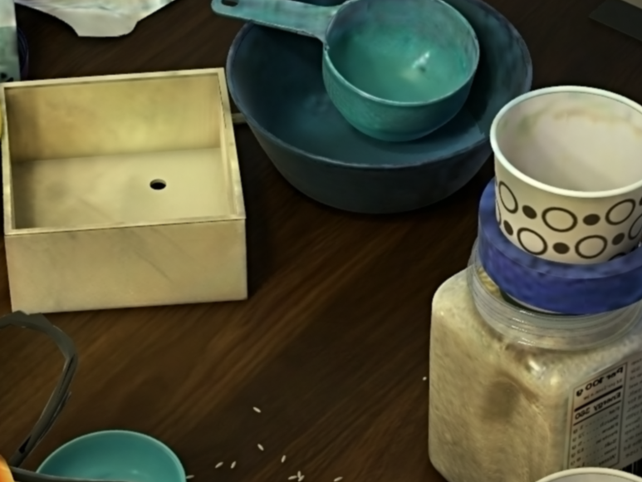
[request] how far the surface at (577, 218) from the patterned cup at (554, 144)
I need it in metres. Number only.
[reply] 0.08
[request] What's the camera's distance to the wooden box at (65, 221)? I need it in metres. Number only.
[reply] 1.94
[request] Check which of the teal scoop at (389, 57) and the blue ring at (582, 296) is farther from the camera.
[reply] teal scoop
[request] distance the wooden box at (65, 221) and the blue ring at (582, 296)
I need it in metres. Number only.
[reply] 0.39
